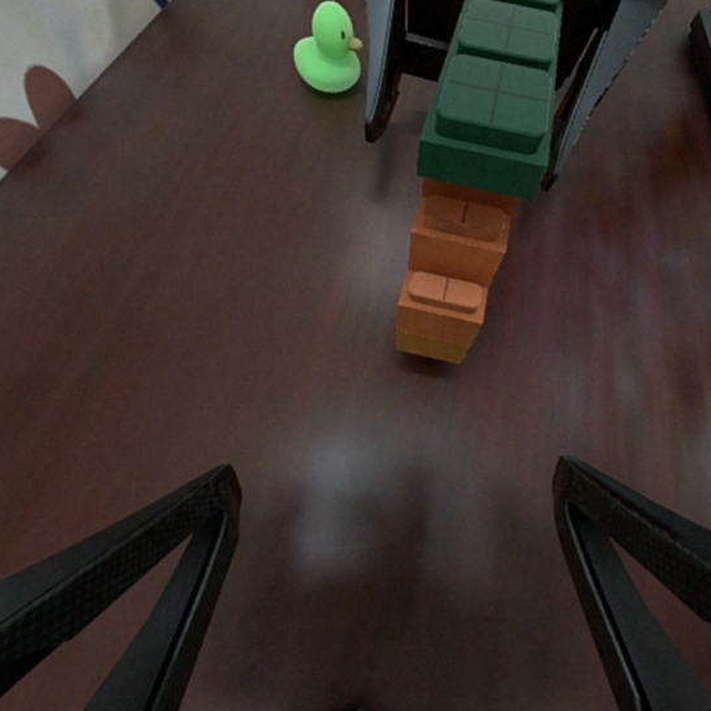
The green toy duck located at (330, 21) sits 0.241m from the camera.
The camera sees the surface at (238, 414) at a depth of 0.175m.
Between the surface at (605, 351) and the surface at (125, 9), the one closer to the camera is the surface at (605, 351).
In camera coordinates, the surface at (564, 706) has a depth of 0.106m.
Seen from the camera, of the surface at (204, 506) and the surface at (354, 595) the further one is the surface at (354, 595).
